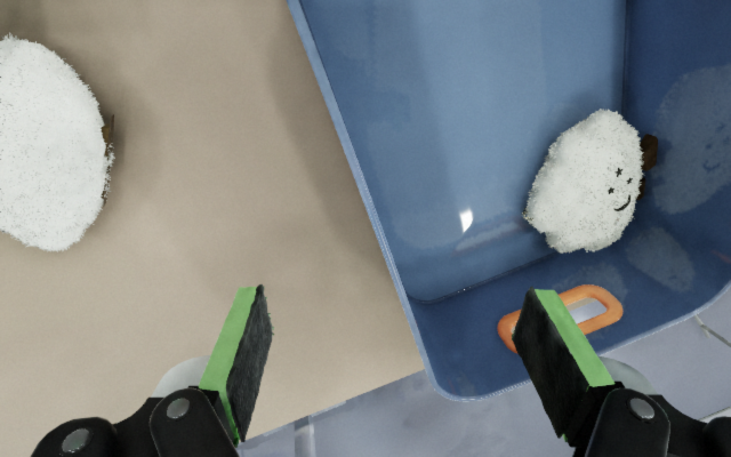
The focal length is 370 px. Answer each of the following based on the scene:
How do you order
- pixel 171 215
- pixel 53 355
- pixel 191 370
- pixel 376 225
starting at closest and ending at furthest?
pixel 191 370, pixel 376 225, pixel 171 215, pixel 53 355

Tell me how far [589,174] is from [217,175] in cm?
23.0

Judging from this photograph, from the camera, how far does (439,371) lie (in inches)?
9.11

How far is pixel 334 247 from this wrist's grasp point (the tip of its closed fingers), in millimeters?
135

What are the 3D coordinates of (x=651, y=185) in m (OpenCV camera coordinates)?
(0.198, -0.030, 0.252)

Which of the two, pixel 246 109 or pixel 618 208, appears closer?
pixel 246 109

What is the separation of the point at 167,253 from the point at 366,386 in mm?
213

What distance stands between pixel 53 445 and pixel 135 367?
246 mm

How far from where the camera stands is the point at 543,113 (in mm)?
232

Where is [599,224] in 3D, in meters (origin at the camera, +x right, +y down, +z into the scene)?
(0.155, -0.003, 0.243)

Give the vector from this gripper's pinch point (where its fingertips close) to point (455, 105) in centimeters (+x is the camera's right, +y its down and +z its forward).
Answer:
(4.4, -9.3, 8.4)

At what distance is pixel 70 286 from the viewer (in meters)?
0.241

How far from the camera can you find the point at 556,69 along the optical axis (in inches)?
8.69

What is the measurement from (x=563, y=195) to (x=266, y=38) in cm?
20.1

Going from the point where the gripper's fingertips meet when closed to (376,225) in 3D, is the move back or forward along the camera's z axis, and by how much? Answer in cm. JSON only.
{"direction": "forward", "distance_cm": 1.9}

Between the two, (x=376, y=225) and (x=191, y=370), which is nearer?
(x=191, y=370)

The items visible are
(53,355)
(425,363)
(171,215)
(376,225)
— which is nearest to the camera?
(376,225)

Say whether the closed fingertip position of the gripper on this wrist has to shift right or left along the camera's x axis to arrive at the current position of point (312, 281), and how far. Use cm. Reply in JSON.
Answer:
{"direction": "left", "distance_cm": 4.9}

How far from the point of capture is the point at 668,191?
241mm

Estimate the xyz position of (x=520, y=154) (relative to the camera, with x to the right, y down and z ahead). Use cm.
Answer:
(10.3, -4.9, 24.2)

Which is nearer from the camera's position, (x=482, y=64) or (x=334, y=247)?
(x=482, y=64)

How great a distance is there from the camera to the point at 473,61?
0.682 ft

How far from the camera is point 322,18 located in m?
0.189

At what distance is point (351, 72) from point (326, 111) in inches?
1.11

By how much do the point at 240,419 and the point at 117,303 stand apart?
0.694 ft

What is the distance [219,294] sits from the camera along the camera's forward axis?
26.5 cm

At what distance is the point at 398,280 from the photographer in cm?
17.0
